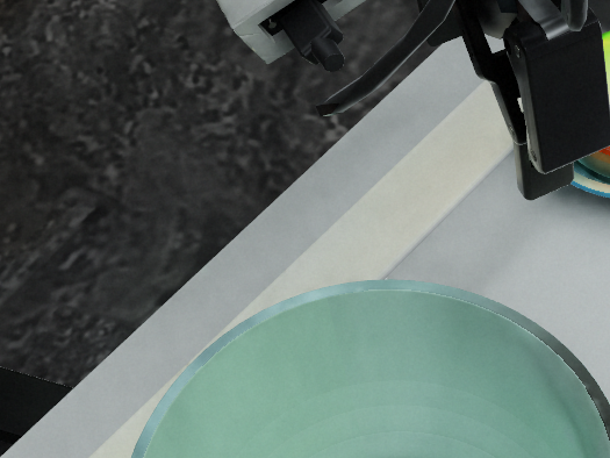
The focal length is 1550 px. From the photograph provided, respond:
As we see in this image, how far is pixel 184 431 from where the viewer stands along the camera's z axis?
525 millimetres

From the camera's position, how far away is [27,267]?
67.10 inches

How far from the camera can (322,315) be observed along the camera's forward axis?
1.763 feet

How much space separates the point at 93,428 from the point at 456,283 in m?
0.155

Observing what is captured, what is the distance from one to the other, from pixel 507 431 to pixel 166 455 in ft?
0.397

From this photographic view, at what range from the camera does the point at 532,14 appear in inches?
19.63

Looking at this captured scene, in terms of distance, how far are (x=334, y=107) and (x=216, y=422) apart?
0.566 feet

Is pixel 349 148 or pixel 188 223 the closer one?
pixel 349 148

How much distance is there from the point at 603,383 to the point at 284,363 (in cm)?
13.0

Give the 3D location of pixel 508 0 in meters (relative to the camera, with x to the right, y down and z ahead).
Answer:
(0.067, -0.076, 0.508)

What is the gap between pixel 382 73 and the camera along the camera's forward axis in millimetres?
381

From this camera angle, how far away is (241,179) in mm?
1737

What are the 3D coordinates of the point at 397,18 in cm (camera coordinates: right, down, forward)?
(11.2, -25.5, 185.9)

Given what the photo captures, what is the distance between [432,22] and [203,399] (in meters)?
0.205

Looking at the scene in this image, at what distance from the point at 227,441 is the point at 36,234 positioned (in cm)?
122.0

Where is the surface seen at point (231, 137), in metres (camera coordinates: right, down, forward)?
(-0.084, -0.105, 1.778)

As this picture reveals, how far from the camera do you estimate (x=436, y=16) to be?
0.365 meters

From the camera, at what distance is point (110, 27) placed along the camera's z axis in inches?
75.77

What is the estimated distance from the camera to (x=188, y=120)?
1.806 m
